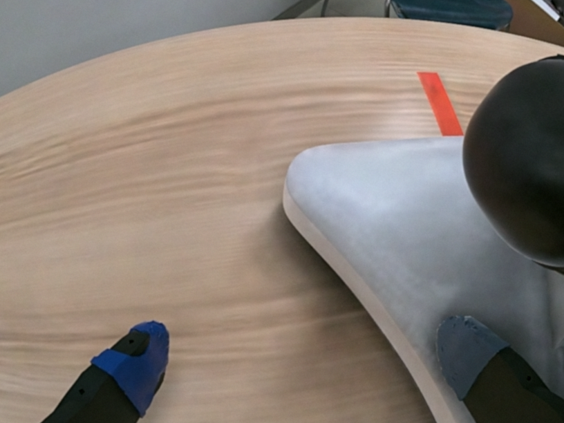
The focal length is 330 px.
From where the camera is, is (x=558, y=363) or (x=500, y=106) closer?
(x=500, y=106)

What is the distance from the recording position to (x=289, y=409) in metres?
0.149

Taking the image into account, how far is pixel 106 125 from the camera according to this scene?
203mm

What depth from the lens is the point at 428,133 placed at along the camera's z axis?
7.86 inches

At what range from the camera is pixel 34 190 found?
0.619ft

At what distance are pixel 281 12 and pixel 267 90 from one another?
1.135 m

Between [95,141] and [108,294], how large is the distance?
10.5cm

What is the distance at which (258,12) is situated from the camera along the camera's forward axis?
1.023 metres

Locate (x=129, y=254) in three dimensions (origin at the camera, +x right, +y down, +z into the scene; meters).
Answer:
(-0.088, 0.024, 0.175)

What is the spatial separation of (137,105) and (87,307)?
13.8 cm

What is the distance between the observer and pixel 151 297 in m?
0.167

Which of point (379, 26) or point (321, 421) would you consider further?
point (379, 26)

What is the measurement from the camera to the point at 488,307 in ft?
0.357

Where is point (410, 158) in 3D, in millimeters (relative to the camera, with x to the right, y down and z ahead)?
(58, -24, 140)

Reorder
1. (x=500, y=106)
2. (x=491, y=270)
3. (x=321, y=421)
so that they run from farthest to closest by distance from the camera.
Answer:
1. (x=321, y=421)
2. (x=491, y=270)
3. (x=500, y=106)

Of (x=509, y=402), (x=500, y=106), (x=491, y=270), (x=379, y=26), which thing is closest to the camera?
(x=500, y=106)

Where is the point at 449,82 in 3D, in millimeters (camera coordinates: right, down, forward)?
(126, -100, 215)

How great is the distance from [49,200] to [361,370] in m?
0.224

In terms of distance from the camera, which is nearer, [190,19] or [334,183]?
[334,183]

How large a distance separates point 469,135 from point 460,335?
70 mm

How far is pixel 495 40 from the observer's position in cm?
23.6

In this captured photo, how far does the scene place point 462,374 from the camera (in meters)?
0.091

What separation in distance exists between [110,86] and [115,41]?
63.1 centimetres
